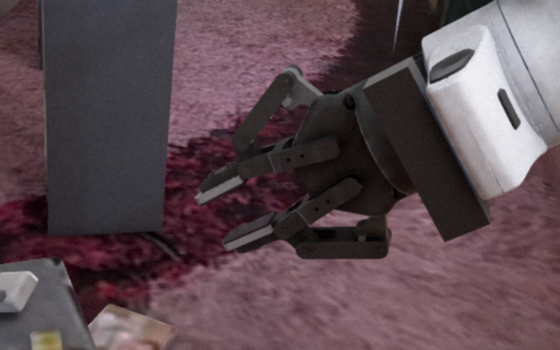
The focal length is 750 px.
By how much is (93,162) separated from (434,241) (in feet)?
1.545

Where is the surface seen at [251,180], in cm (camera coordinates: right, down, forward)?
(-4.2, 0.8, 111.3)

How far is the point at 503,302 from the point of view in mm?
930

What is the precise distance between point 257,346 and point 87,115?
1.065ft

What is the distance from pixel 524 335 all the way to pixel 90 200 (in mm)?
544

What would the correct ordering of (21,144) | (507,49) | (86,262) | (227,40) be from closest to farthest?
1. (507,49)
2. (86,262)
3. (21,144)
4. (227,40)

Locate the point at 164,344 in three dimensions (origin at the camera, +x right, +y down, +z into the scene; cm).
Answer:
(-12.0, 17.5, 77.2)

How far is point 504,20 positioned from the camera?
1.285 feet

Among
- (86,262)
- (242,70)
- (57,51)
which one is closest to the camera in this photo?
(57,51)

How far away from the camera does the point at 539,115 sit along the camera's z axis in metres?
0.385

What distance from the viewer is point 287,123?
4.280ft

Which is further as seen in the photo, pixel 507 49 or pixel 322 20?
pixel 322 20

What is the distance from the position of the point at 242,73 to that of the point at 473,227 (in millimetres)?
1141

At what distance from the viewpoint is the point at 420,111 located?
36.3 centimetres

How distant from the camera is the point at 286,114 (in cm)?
134.0

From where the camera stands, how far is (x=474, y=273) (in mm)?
977

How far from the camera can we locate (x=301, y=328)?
836mm

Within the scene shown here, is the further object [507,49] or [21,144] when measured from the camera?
[21,144]

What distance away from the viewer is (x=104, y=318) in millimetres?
793

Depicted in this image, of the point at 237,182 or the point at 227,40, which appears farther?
the point at 227,40

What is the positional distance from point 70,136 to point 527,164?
613 mm

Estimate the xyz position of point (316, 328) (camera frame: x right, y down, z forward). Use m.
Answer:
(0.041, 0.173, 0.839)

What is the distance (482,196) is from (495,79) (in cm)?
5.9
